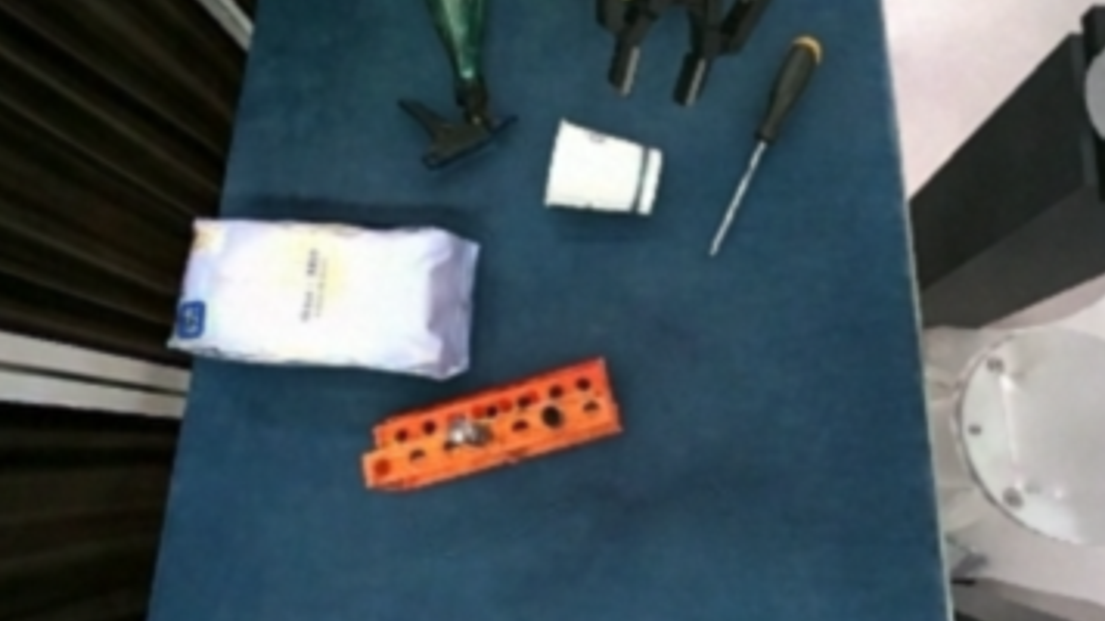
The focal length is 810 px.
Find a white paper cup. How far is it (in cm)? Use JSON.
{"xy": [609, 181], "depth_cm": 65.4}
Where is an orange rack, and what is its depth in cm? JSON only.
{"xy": [442, 464], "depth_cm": 56.8}
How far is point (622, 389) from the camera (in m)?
0.65
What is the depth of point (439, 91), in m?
0.77
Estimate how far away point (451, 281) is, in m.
0.67
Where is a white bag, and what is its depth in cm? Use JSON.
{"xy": [330, 312], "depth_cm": 64.6}
